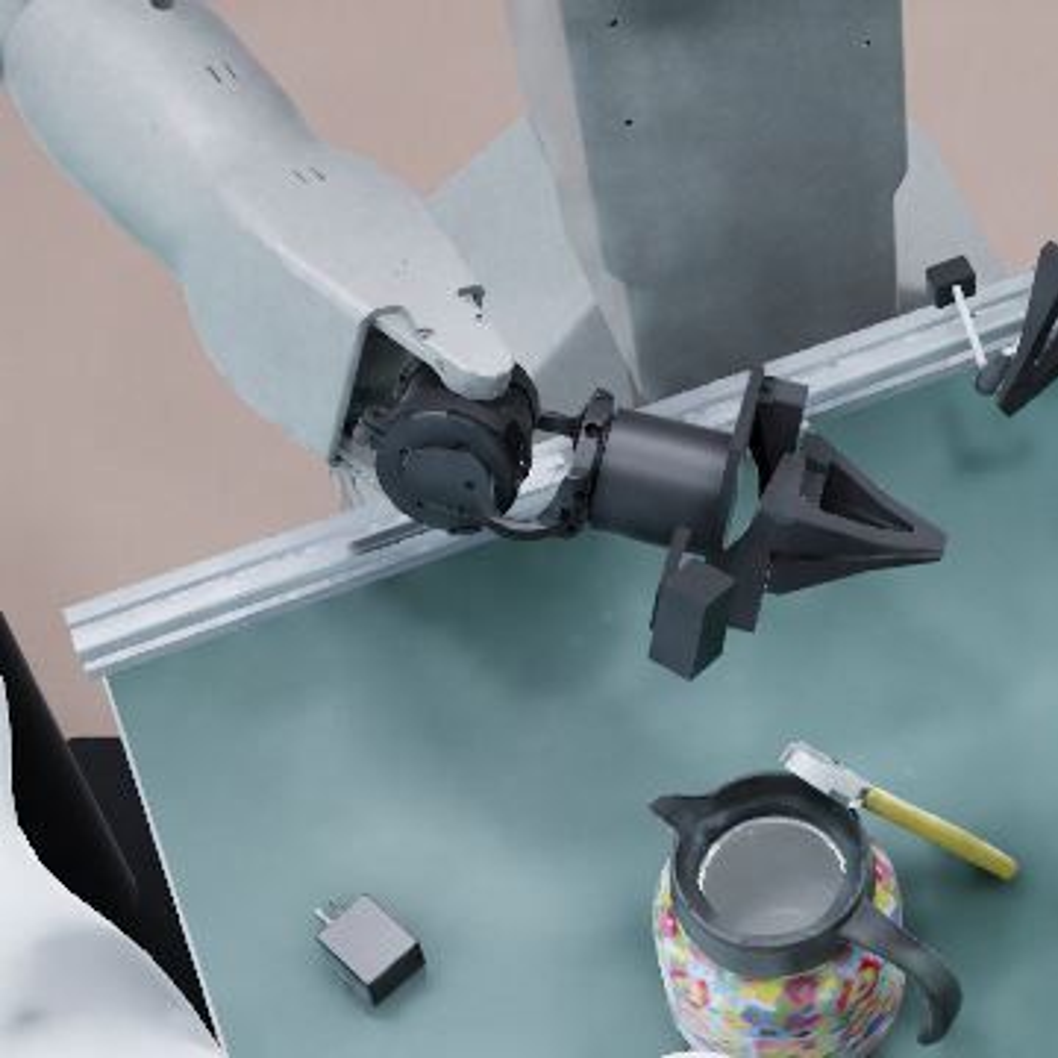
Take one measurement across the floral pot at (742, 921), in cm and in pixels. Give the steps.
Real size: about 11.4 cm
Opposite edges: (655, 945), (899, 897)
Apparent size = sqrt((899 - 655)^2 + (945 - 897)^2) = 249 px
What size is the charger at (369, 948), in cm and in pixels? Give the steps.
Real size: about 4.6 cm
Opposite edges: (338, 917), (405, 984)
Apparent size = sqrt((405 - 338)^2 + (984 - 917)^2) = 95 px
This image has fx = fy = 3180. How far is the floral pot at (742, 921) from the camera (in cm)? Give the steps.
Distance = focal length * real size / apparent size = 3180 * 11.4 / 249 = 145.6 cm
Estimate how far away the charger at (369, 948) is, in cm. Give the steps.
Distance = focal length * real size / apparent size = 3180 * 4.6 / 95 = 154.0 cm
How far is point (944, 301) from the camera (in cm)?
172.7
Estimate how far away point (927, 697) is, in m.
1.63
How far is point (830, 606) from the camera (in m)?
1.66
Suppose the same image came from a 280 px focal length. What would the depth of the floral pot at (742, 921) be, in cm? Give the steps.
Distance = focal length * real size / apparent size = 280 * 11.4 / 249 = 12.8 cm
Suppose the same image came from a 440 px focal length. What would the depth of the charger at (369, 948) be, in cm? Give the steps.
Distance = focal length * real size / apparent size = 440 * 4.6 / 95 = 21.3 cm
